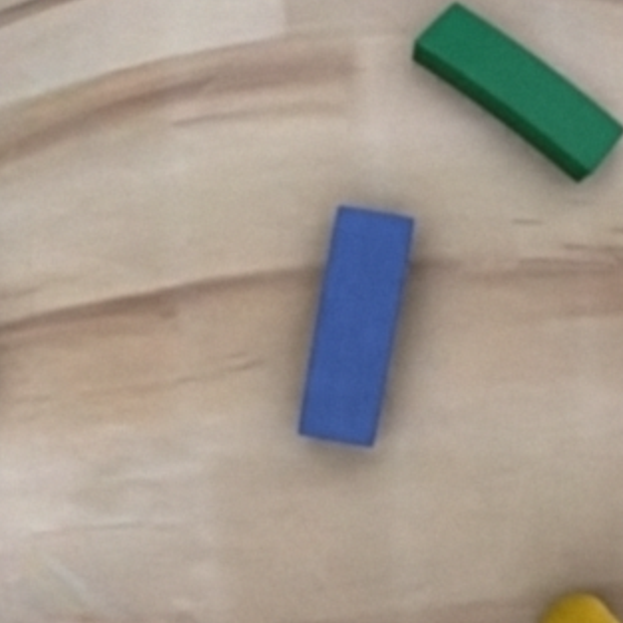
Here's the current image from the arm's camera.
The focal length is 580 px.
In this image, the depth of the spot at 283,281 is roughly 20cm.
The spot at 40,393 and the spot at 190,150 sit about 11cm from each other.
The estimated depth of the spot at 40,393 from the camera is 21cm.
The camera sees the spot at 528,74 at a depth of 18cm.
